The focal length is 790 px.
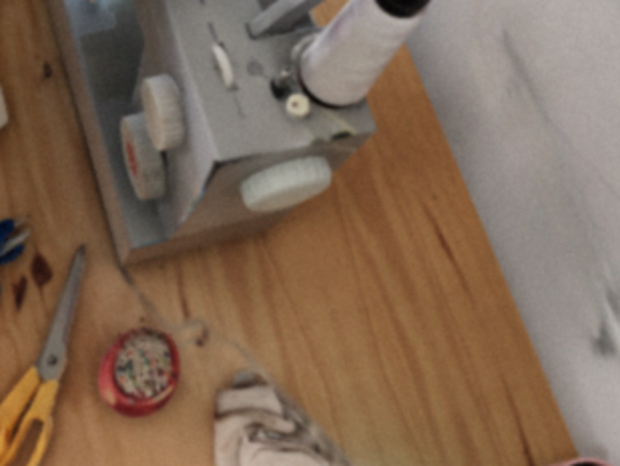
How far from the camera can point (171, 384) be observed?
68.9cm

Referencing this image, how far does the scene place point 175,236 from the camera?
685 mm

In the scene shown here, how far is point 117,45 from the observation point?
0.723 meters

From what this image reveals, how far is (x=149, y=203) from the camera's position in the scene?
27.30 inches

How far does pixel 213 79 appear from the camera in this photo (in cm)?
52.5

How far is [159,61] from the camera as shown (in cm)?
57.9

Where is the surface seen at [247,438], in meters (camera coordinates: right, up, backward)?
(-0.060, -0.183, -0.734)

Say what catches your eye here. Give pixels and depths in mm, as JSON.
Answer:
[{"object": "yellow handled scissors", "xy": [53, 360], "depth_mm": 707}, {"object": "white thread cone", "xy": [348, 73], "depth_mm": 500}, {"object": "red pincushion", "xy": [133, 372], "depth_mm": 680}]

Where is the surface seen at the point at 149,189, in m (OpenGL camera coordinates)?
(-0.132, 0.036, -0.634)

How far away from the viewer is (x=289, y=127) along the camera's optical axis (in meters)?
0.532

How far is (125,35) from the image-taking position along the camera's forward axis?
0.728 metres
